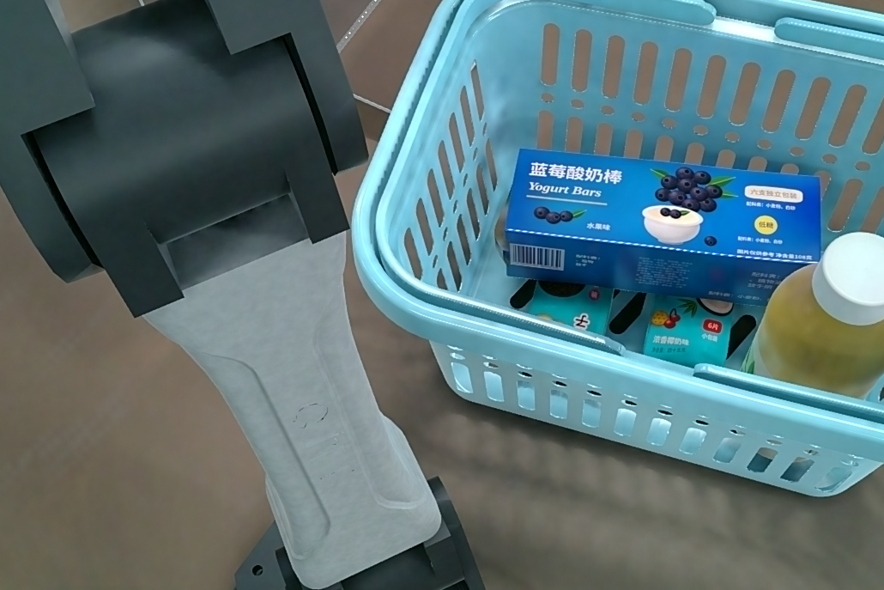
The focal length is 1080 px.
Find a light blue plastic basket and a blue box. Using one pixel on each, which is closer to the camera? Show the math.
Light blue plastic basket: pixel (477, 328), depth ~ 49.1 cm
Blue box: pixel (735, 239), depth ~ 60.5 cm
Depths: 49.1 < 60.5
Closer to the camera: light blue plastic basket
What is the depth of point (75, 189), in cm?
26.9
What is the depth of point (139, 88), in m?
0.270
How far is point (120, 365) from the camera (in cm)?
69.1
